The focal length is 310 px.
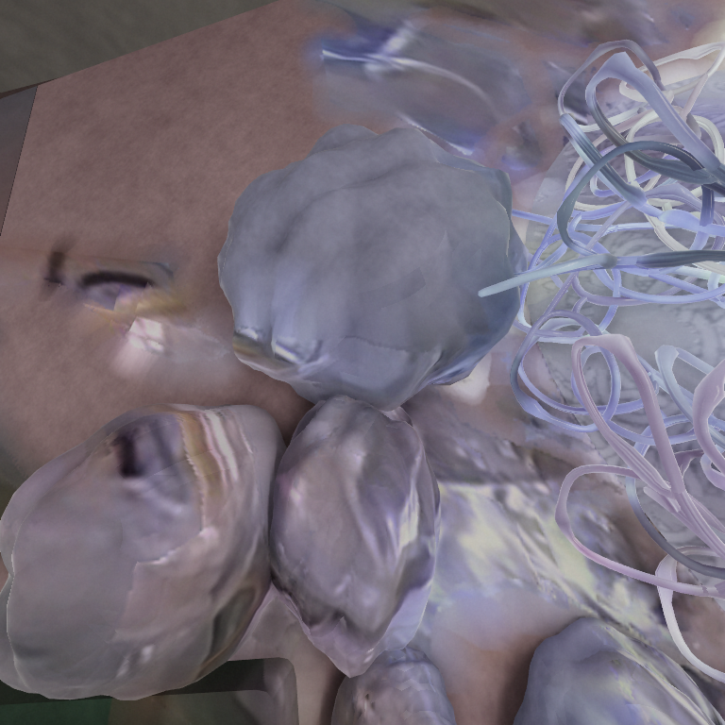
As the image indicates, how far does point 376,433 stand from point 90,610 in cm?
12.8

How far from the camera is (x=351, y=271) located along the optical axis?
15.5cm

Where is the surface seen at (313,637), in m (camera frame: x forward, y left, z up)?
(0.155, 0.024, -0.136)

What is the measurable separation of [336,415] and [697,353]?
0.194m

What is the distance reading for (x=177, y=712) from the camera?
163mm

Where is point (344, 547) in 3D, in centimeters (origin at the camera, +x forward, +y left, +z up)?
(14.4, 0.8, -8.5)

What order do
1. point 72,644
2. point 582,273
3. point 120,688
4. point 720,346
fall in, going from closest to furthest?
point 72,644, point 120,688, point 720,346, point 582,273

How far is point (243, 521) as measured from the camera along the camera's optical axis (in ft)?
0.501

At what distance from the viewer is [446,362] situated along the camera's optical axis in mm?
179

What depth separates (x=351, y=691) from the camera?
16.3 centimetres

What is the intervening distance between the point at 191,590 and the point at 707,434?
0.210m

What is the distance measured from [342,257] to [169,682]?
8.22 inches

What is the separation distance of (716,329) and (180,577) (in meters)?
0.278

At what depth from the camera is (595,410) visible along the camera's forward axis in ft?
0.493

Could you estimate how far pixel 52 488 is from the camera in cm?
12.6

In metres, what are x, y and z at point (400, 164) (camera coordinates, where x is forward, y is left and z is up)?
(0.168, -0.020, 0.106)

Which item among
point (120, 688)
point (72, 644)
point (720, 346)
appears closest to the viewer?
point (72, 644)

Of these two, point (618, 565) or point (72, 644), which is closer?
point (72, 644)

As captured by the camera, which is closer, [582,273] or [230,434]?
[230,434]

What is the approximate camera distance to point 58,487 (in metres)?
0.125

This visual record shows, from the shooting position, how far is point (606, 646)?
15.1cm

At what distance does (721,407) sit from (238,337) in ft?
0.859

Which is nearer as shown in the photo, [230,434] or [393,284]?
[393,284]
